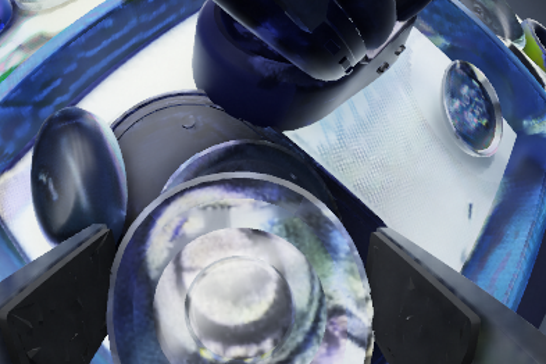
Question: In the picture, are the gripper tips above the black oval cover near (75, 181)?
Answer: No

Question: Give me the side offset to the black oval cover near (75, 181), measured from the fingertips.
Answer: Left: 6.7cm

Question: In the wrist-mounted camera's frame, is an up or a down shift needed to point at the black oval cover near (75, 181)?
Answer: Up

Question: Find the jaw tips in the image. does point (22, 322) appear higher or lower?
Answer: Lower

